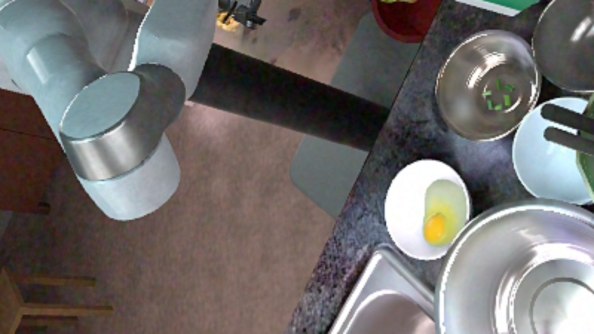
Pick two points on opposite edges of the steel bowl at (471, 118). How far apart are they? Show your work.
Real size ≈ 16.5 cm
Opposite edges: (447, 126), (529, 44)
Size in pixels = sqrt((529 - 447)^2 + (126 - 44)^2) = 116 px
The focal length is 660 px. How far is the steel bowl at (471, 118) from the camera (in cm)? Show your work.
Depth = focal length * real size / size in pixels = 660 * 16.5 / 116 = 93.9 cm
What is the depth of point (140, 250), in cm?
291.3
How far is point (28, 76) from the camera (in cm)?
79.1
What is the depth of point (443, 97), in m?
1.01
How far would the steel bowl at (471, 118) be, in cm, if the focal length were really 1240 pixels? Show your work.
Depth = focal length * real size / size in pixels = 1240 * 16.5 / 116 = 176.4 cm
